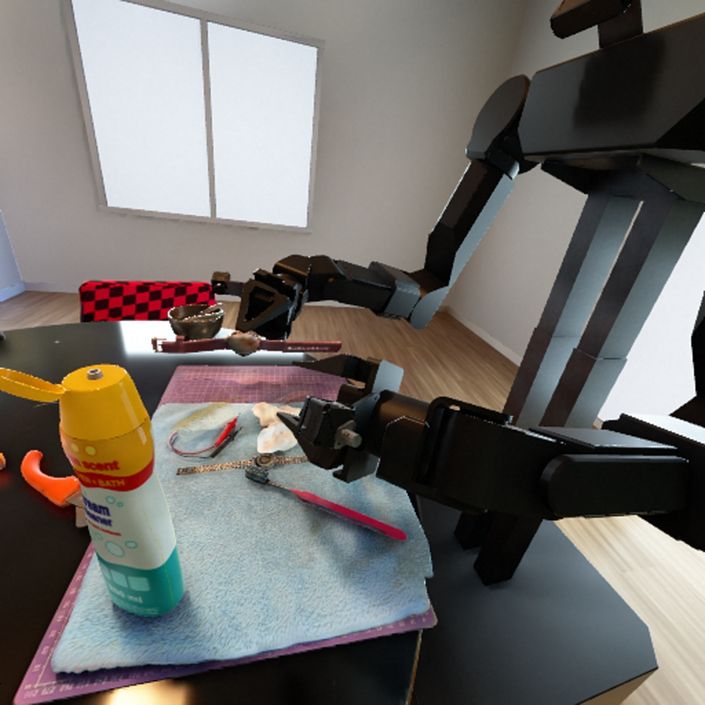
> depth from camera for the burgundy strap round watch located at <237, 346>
Roughly 434 millimeters from the viewpoint.
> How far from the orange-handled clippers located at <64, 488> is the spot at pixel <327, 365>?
Estimated: 308 millimeters.
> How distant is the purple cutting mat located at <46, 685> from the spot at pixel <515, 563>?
That's roughly 901 millimeters.
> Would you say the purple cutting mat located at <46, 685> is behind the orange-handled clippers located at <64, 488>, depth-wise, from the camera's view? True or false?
False
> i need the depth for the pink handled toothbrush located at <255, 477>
The depth is 381 millimeters.
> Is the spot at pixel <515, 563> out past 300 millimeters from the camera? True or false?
True
